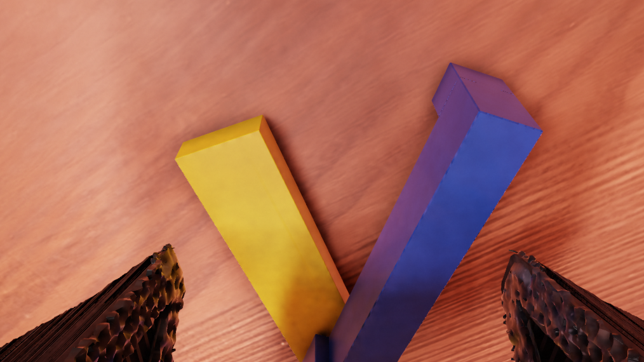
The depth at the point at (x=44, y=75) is 140 millimeters.
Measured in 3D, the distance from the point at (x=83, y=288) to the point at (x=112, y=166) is 56 millimeters.
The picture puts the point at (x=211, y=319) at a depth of 192 millimeters.
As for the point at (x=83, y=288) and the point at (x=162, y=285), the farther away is the point at (x=83, y=288).
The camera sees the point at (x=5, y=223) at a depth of 167 millimeters.
